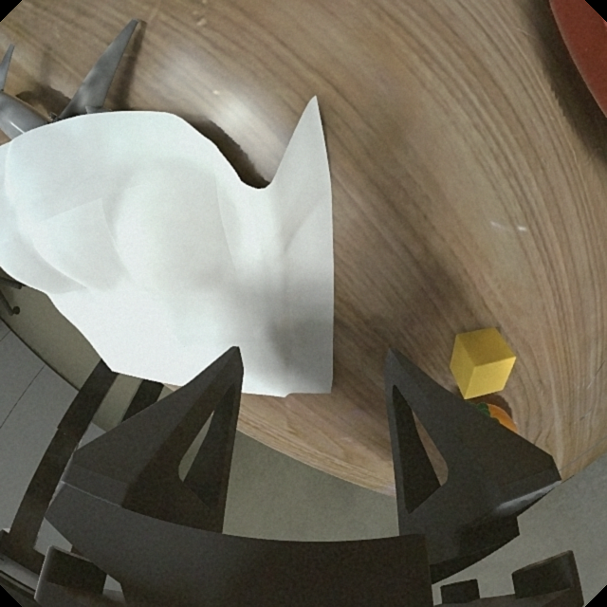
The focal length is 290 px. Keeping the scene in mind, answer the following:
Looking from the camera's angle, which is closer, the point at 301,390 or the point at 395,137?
the point at 395,137

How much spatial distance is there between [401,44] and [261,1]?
55mm

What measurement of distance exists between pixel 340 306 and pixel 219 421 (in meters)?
0.075

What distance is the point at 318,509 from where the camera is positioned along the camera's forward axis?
938mm

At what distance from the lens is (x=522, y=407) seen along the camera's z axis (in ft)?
0.612

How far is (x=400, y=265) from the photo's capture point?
0.399 feet

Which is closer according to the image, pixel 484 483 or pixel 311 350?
pixel 484 483

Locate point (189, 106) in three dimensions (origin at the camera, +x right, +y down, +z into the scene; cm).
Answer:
(-4.4, -7.6, 8.6)

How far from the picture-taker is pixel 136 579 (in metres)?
0.025

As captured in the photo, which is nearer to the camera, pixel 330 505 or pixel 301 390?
pixel 301 390

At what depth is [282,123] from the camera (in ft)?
0.300

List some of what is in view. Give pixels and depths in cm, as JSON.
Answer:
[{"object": "yellow block", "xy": [474, 350], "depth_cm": 12.8}, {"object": "white cloth", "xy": [158, 200], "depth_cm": 8.1}, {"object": "grey toy plane", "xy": [86, 102], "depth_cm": 6.7}]

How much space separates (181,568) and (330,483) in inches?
47.18

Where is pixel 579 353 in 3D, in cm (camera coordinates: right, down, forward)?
(22.6, 4.1, 15.3)

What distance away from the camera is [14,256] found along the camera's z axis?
7.5 cm

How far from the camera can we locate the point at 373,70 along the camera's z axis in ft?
0.257

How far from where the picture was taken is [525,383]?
169 mm

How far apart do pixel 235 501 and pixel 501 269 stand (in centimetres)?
168.2
